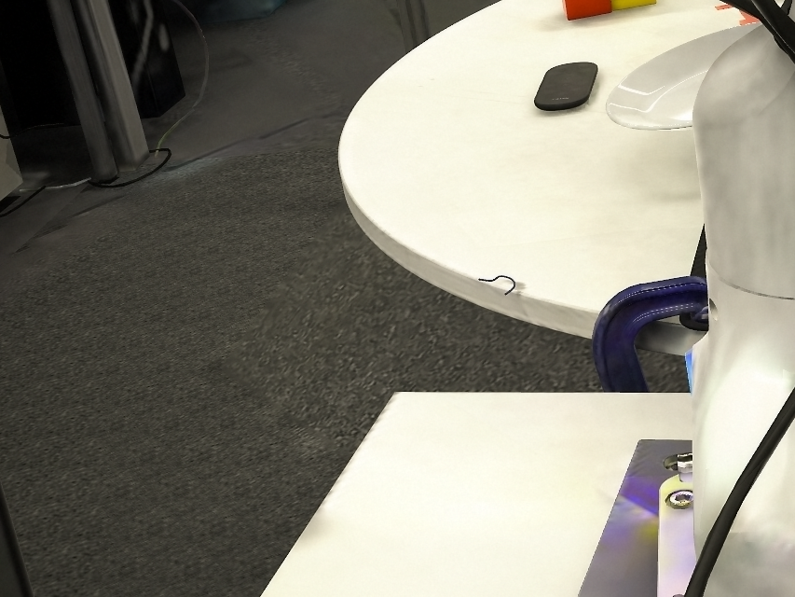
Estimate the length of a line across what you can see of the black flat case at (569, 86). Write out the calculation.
True size ≈ 5.4 cm
Edges: (539, 86), (592, 86)
Apparent size = 592 - 539 = 53 px
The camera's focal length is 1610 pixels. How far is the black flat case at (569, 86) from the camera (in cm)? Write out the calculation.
Depth = focal length * true size / apparent size = 1610 * 5.4 / 53 = 164.0 cm
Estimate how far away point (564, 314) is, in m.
1.152
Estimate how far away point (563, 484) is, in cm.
89.2
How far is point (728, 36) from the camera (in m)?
1.321
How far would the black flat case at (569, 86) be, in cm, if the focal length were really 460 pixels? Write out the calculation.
Depth = focal length * true size / apparent size = 460 * 5.4 / 53 = 46.9 cm
